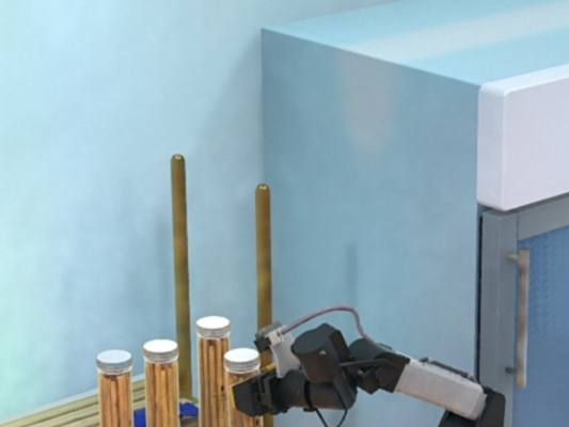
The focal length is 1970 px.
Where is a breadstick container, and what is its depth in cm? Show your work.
Location: (115, 425)
Endpoints: (99, 424), (133, 423)
Size in the image = sqrt((133 - 99)**2 + (424 - 423)**2) = 34 px
Physical size ~ 5.2 cm
Distance = focal length * physical size / size in the image = 1970 * 5.2 / 34 = 301.3 cm
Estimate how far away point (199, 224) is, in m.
3.52
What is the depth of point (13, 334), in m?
3.32
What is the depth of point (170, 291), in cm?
352.1
